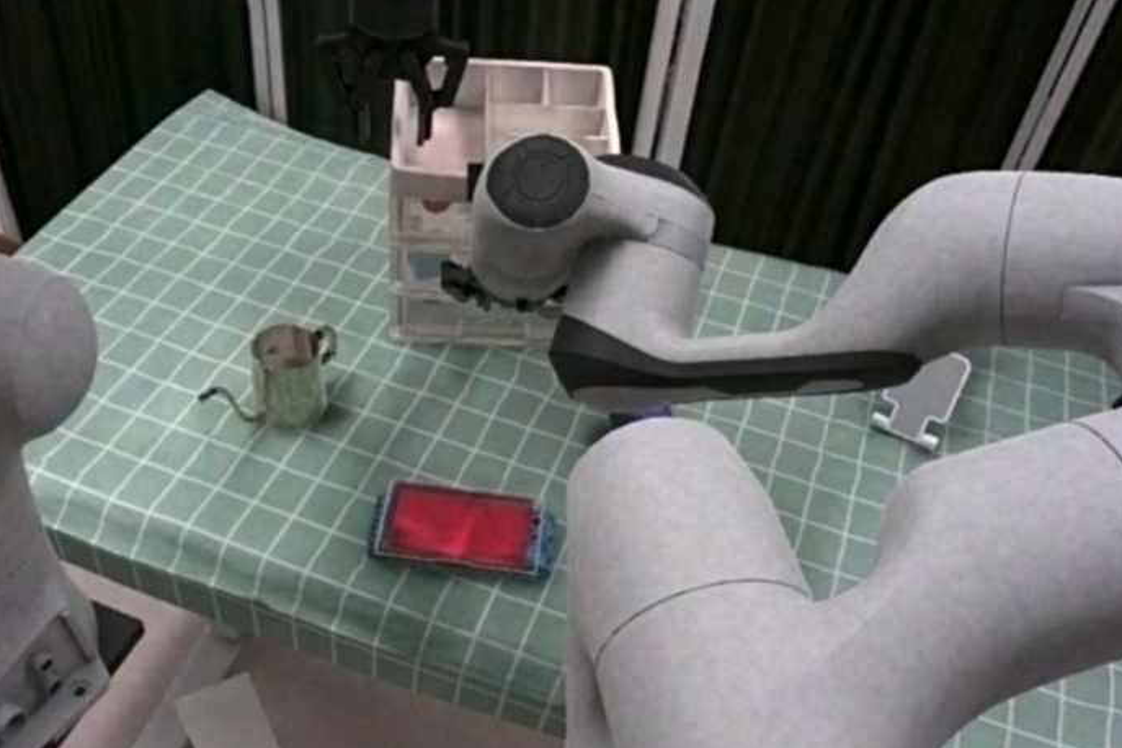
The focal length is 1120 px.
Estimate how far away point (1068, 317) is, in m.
0.651
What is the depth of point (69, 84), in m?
1.669
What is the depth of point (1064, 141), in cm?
137.5
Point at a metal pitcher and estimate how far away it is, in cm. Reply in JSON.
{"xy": [281, 394], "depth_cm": 103.6}
